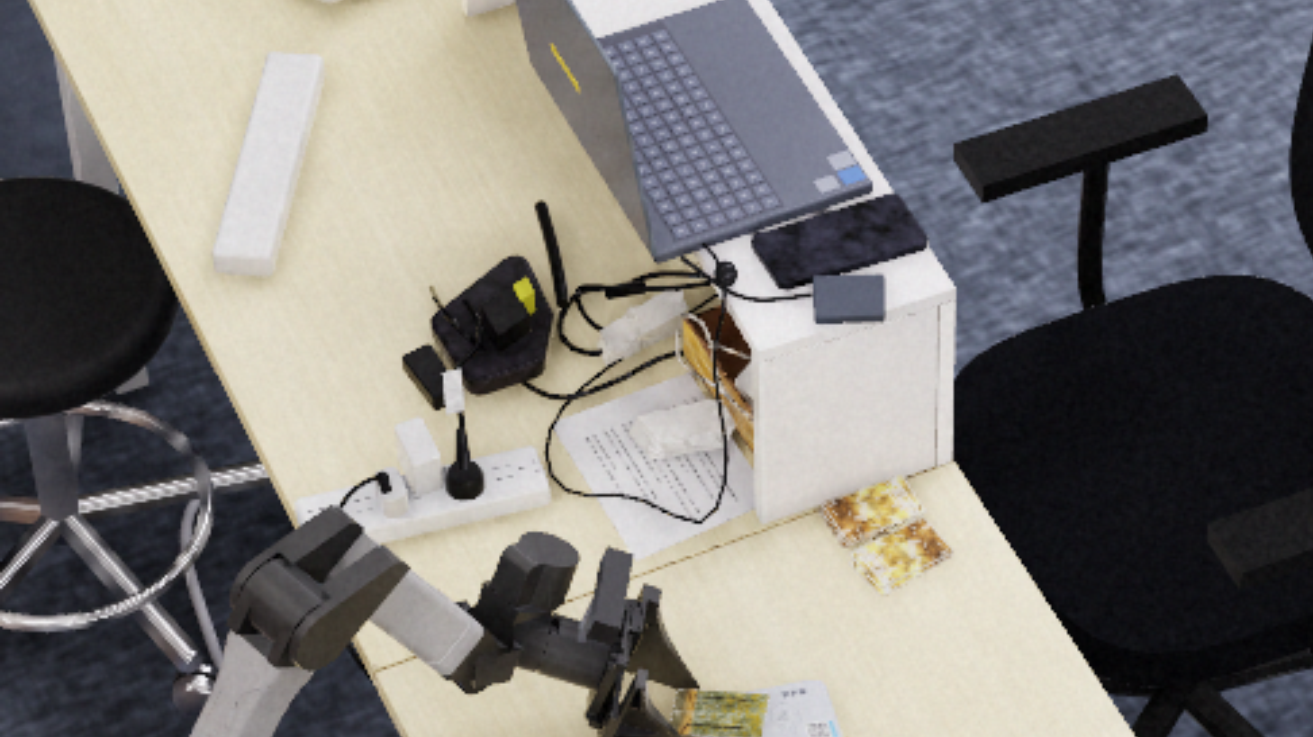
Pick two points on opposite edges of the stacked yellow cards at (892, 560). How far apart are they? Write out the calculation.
Actual span ≈ 8.9 cm
Opposite edges: (860, 577), (941, 537)
Apparent span = √((941 − 860)² + (577 − 537)²) = 90 px
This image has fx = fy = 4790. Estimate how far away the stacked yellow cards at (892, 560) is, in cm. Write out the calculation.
Depth = focal length × actual span ÷ apparent span = 4790 × 8.9 ÷ 90 = 473.7 cm
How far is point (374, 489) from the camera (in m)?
4.534
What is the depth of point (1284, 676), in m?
5.375
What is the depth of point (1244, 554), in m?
4.575
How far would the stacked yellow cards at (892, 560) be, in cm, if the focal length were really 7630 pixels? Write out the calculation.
Depth = focal length × actual span ÷ apparent span = 7630 × 8.9 ÷ 90 = 754.5 cm
